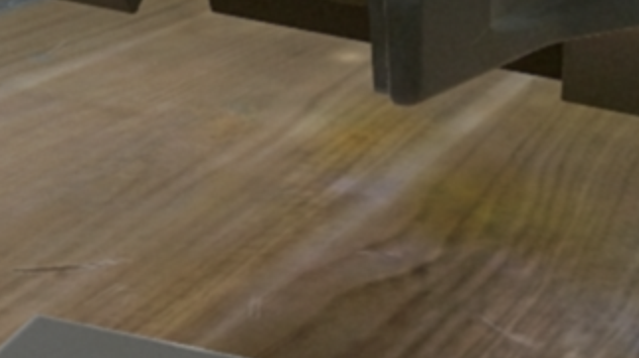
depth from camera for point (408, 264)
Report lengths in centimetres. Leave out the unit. 42.1
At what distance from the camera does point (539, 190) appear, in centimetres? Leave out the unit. 49.7
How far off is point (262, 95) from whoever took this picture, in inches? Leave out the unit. 22.0
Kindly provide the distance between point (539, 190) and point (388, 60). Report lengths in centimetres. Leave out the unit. 42.8
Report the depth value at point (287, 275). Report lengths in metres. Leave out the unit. 0.401
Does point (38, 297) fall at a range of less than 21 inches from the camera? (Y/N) Y
